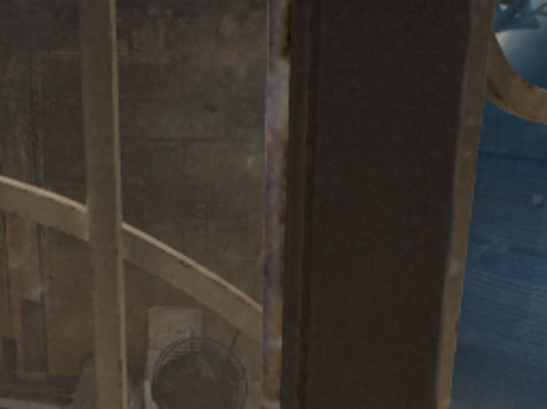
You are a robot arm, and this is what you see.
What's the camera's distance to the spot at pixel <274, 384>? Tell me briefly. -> Measured from the camera, the spot at pixel <274, 384> is 14.9 centimeters away.
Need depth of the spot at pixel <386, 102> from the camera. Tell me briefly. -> Along the camera's viewing axis, the spot at pixel <386, 102> is 13.6 centimeters out.
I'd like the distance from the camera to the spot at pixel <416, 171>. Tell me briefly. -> The range from the camera to the spot at pixel <416, 171> is 13.9 centimeters.
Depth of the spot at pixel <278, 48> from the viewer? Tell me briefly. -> The spot at pixel <278, 48> is at a depth of 13.8 centimeters.
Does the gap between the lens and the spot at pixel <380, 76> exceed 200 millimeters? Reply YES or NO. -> NO
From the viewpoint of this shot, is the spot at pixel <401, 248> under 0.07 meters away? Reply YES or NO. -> NO
